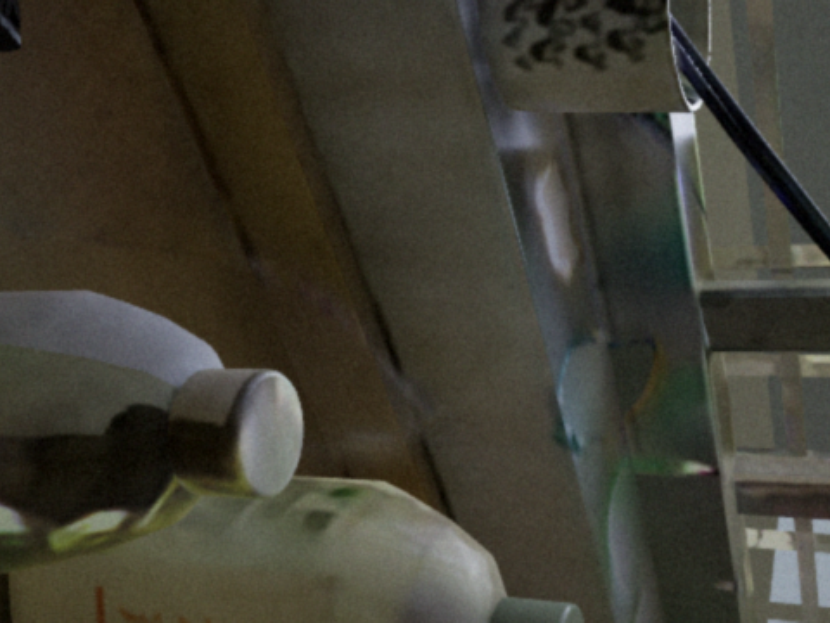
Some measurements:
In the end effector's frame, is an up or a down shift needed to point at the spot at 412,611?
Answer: down
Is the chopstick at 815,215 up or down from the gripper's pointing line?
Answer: up
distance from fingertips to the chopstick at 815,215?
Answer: 34.5 cm
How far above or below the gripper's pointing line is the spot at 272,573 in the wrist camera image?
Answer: 7.6 cm down
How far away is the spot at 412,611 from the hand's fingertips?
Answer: 19.2 cm
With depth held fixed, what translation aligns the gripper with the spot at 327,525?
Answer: 1.5 cm right, 6.0 cm down
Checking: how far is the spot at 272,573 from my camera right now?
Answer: 36.2 cm
